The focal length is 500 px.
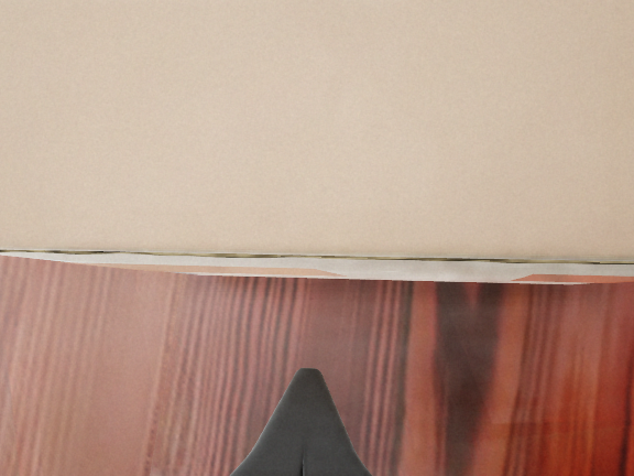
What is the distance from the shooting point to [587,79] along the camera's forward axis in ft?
0.22

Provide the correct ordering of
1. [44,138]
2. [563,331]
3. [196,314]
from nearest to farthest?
[44,138] < [563,331] < [196,314]

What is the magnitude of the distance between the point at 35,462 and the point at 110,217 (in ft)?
0.62

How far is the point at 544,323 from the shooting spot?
17.0 cm

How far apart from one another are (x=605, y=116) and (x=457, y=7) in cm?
2.6

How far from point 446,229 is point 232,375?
148 mm

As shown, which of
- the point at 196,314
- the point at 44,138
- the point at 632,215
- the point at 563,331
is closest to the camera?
the point at 632,215

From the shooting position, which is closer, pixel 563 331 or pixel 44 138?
pixel 44 138

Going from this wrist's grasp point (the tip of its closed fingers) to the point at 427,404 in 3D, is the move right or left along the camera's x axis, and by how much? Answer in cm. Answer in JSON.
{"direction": "right", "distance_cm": 4.1}

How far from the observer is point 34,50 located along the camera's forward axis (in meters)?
0.09

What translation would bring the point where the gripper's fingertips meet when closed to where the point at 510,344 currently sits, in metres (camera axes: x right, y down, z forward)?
(0.068, 0.004, 0.065)

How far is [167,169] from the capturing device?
83 millimetres

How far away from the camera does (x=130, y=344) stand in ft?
0.69

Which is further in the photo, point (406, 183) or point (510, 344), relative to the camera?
point (510, 344)

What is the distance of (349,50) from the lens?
7.7 centimetres

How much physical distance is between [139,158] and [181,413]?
0.15 meters

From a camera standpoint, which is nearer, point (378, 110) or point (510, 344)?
point (378, 110)

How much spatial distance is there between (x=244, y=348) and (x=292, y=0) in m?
0.14

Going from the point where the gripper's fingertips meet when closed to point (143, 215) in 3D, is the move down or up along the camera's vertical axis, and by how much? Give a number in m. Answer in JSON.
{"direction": "up", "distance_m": 0.037}

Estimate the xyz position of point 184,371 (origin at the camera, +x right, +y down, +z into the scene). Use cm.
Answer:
(-5.4, 5.5, 20.3)

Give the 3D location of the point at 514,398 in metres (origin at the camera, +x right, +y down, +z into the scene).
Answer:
(0.067, 0.054, 0.170)

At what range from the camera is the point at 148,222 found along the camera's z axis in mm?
83

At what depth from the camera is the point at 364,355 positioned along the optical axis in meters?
0.18

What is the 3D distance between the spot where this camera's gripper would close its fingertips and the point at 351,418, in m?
0.08

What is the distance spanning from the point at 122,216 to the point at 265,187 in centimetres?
2.6

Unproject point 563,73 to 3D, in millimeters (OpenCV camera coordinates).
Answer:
(34, -23, 69)

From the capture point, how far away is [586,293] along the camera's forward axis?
0.550 ft
